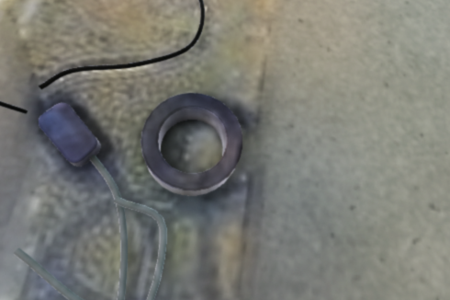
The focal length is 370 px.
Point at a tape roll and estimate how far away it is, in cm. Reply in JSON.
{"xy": [174, 104], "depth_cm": 44.0}
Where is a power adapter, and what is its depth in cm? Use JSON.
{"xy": [61, 127], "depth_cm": 43.2}
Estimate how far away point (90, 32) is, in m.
0.508
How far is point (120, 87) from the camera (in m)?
0.486
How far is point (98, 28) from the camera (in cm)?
51.2
